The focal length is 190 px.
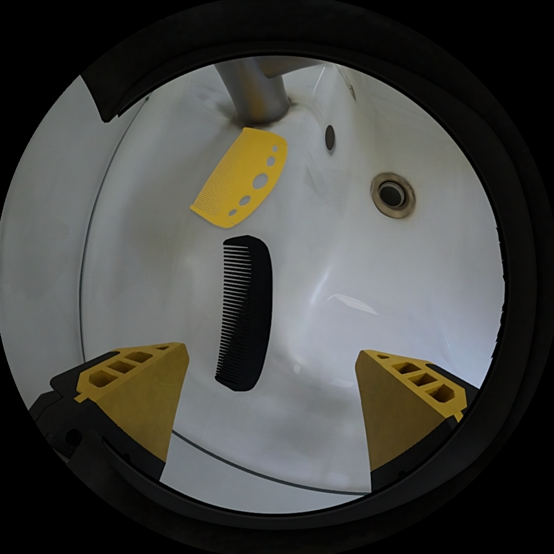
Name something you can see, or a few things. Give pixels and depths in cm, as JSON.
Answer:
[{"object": "yellow comb", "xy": [258, 142], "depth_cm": 12.9}, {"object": "black comb", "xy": [249, 369], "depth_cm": 12.9}, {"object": "brass sink drain", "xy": [406, 207], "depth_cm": 21.2}]

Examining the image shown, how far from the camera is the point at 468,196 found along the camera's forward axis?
163 mm

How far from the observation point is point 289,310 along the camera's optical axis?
6.56 inches

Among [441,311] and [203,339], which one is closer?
[203,339]

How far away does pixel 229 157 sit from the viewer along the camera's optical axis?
134mm

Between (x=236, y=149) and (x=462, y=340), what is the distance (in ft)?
1.026

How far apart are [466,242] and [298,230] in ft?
0.771

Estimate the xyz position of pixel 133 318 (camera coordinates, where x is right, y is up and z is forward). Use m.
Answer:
(-0.121, -0.036, 0.131)

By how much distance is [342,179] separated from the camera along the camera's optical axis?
0.199 metres

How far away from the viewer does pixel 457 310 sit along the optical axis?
166 mm

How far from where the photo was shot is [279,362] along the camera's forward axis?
5.23 inches

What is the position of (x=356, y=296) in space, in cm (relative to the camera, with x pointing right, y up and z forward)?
(9.2, -2.2, 21.2)

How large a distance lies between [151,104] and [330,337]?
0.841ft

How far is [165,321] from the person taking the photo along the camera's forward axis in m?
0.151

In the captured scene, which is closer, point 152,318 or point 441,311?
point 152,318

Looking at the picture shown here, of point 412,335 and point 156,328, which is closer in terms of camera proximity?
point 156,328

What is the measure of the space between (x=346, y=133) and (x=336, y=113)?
3.5cm

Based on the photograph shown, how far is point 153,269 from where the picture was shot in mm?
137
